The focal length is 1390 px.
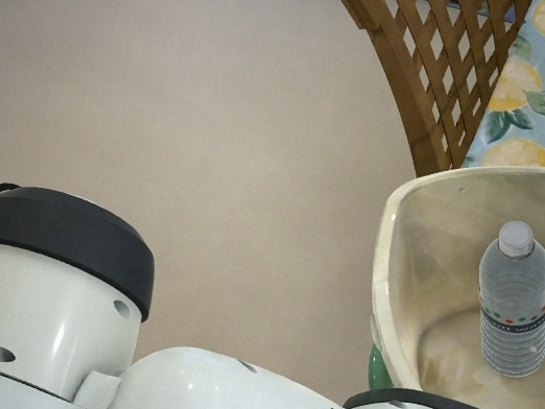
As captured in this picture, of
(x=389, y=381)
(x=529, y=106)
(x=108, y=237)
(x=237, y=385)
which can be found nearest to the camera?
(x=237, y=385)

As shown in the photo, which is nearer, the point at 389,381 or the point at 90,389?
the point at 90,389

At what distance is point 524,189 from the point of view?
122.2cm

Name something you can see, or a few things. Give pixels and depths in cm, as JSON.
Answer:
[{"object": "clear water bottle", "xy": [514, 339], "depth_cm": 126.9}]

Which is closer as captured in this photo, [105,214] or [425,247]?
[105,214]

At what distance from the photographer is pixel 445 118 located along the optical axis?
1.678 m

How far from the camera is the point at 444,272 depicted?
52.69 inches

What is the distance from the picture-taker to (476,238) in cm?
129.8

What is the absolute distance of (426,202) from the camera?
125.3 centimetres

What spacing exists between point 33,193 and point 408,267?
2.140 ft

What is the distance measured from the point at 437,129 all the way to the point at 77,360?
3.383ft

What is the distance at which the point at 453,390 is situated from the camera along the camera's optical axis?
1.346 metres

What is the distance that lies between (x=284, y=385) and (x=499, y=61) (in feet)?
3.940

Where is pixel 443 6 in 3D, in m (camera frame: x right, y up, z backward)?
(0.199, 0.230, -1.620)

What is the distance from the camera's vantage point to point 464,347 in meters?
1.370

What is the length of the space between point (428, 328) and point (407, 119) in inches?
12.00

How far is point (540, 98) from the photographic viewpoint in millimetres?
1526

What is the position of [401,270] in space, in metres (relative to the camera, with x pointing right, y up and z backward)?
(0.119, -0.061, -1.276)
